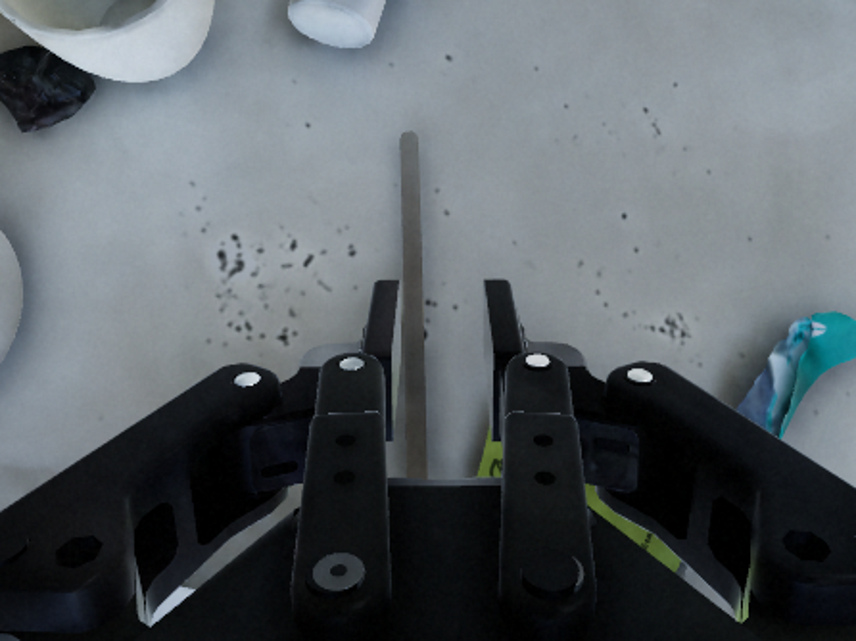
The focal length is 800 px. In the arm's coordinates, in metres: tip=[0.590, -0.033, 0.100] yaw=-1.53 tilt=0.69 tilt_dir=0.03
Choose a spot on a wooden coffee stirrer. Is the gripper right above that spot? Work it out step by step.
Wooden coffee stirrer: at (415, 344)
Going straight down, the gripper lands at: (443, 347)
Offset right in the picture ≈ -0.008 m
Offset up in the picture ≈ 0.000 m
Picture right, in the arm's axes = (cos(yaw), sin(yaw)) = (cos(-1.53), sin(-1.53)) = (0.041, -0.999)
Picture up, in the arm's axes = (-sin(yaw), cos(yaw)) = (0.999, 0.041)
Move = offset right × picture right + offset up × picture up = -0.008 × (0.041, -0.999) + 0.000 × (0.999, 0.041) = (0.000, 0.008) m
New position = tip + move = (0.590, -0.033) + (0.000, 0.008) = (0.590, -0.025) m
Distance to move = √(0.000² + 0.008²) = 0.008 m
Lined up (within 0.02 m)? 0.008 < 0.02, so yes
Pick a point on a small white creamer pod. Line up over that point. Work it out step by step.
Small white creamer pod: at (350, 18)
Going straight down, the gripper lands at: (443, 347)
Offset right in the picture ≈ -0.028 m
Offset up in the picture ≈ 0.099 m
Picture right, in the arm's axes = (cos(yaw), sin(yaw)) = (cos(-1.53), sin(-1.53)) = (0.041, -0.999)
Picture up, in the arm's axes = (-sin(yaw), cos(yaw)) = (0.999, 0.041)
Move = offset right × picture right + offset up × picture up = -0.028 × (0.041, -0.999) + 0.099 × (0.999, 0.041) = (0.098, 0.032) m
New position = tip + move = (0.590, -0.033) + (0.098, 0.032) = (0.688, -0.001) m
Distance to move = √(0.098² + 0.032²) = 0.103 m
Lined up already (within 0.02 m)? 0.103 ≥ 0.02, so no
